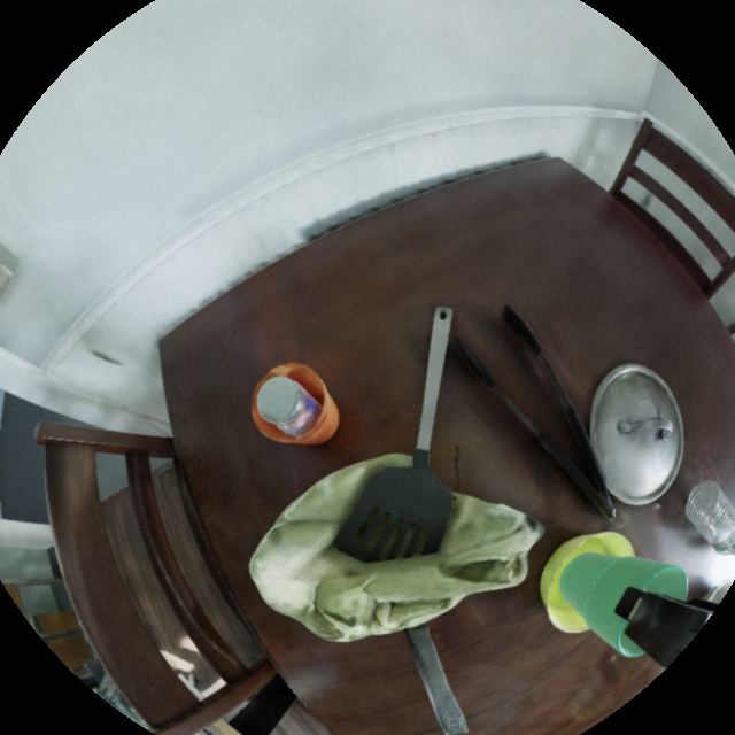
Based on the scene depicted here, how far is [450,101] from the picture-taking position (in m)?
0.332

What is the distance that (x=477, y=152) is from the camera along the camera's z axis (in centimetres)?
44.2

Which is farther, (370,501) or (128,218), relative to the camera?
(128,218)

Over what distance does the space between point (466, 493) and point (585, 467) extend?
0.153 metres

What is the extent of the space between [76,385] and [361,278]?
25.05 inches

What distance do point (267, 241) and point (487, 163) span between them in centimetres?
47.7

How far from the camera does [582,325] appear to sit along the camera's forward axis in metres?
0.330

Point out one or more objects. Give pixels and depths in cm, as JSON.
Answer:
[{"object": "utensil", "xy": [388, 488], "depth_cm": 21.3}, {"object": "black cooking utensils", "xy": [458, 345], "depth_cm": 32.0}, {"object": "silver pot lid", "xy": [648, 433], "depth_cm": 24.9}, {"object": "chair", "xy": [642, 213], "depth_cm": 46.2}, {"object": "light green cloth", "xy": [337, 588], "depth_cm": 18.3}]

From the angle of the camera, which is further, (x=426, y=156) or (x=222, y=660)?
(x=426, y=156)

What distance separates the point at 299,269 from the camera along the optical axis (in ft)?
1.429

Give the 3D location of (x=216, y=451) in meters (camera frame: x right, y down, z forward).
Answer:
(-0.203, 0.113, 0.345)

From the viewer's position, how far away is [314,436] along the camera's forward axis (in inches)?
10.88

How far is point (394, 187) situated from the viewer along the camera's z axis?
17.94 inches

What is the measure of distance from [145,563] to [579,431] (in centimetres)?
183.2

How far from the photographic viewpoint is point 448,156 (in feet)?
1.420

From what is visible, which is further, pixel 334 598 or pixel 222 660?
pixel 222 660

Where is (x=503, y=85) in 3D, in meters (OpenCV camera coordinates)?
(0.250, -0.518, 0.315)

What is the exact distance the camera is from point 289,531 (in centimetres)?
20.8
